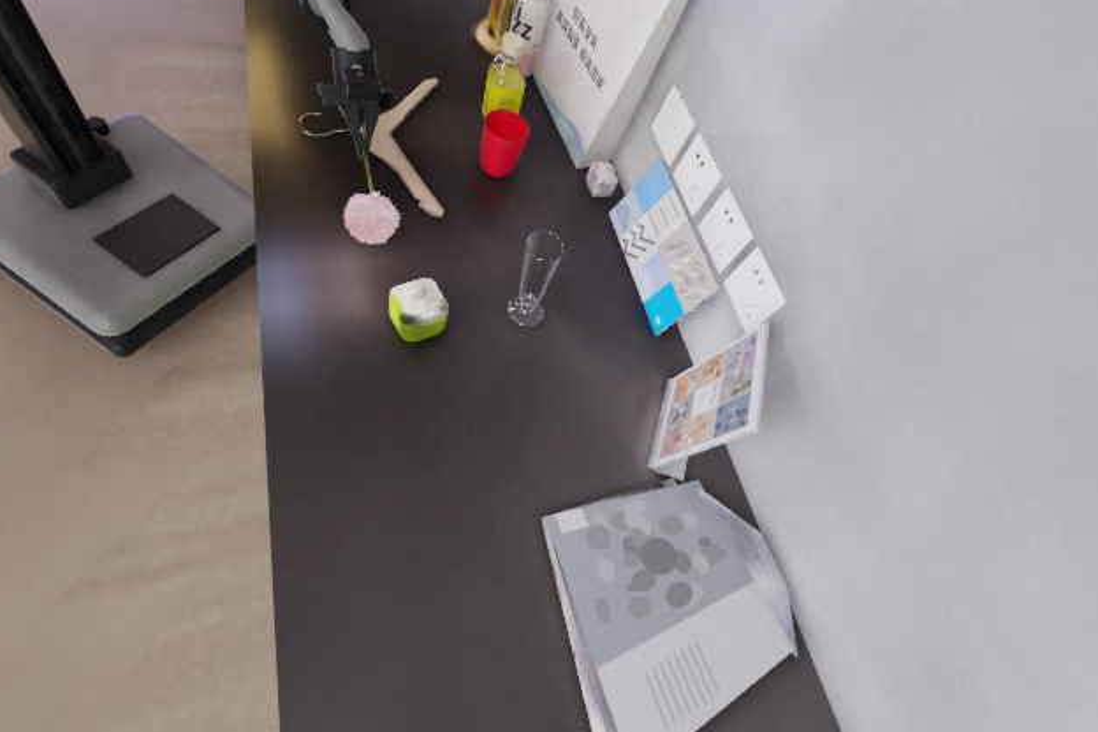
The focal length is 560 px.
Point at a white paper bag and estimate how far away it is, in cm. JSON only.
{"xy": [592, 67], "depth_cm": 92.6}
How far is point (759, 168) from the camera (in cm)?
70.7
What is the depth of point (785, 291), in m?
0.690
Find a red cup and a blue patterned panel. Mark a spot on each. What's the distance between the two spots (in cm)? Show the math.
Red cup: pixel (498, 159), depth ≈ 90.2 cm
Blue patterned panel: pixel (666, 264), depth ≈ 87.9 cm
Gap across the image ≈ 31.9 cm
Depth gap = 90.2 - 87.9 = 2.3 cm
Total distance = √(gap across the image² + depth gap²) = √(31.9² + 2.3²) = 32.0 cm
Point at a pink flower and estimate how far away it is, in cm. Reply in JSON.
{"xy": [370, 217], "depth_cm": 73.6}
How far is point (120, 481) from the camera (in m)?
1.212
